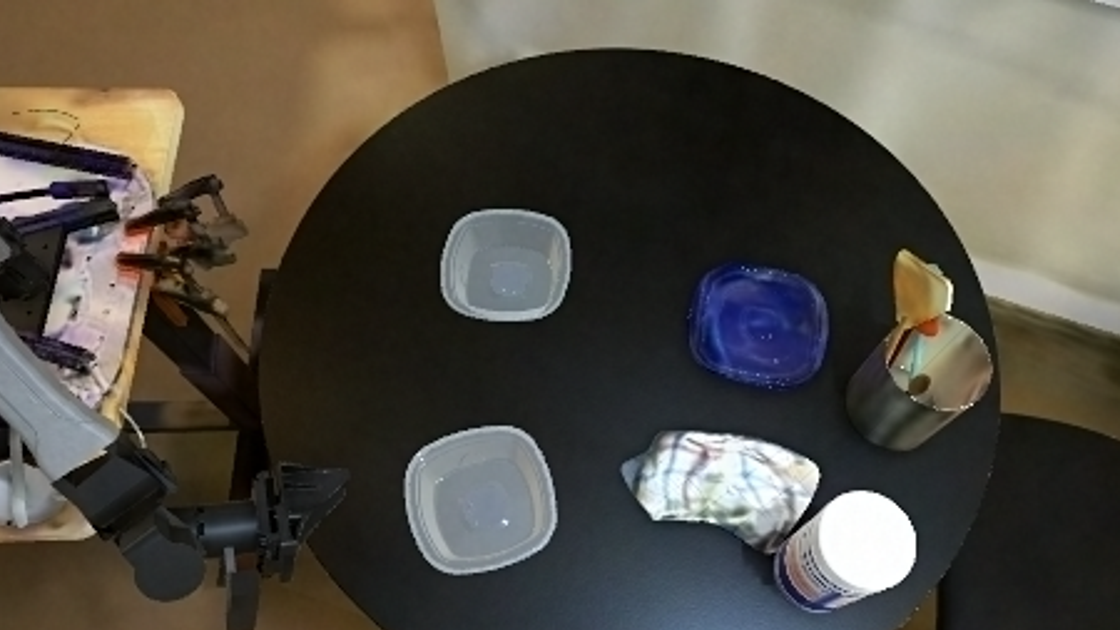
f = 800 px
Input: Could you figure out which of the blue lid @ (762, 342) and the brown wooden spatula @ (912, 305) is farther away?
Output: the blue lid
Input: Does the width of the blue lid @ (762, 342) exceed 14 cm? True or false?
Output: true
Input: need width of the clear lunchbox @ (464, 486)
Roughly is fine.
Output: 18 cm
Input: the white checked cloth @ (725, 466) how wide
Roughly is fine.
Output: 13 cm
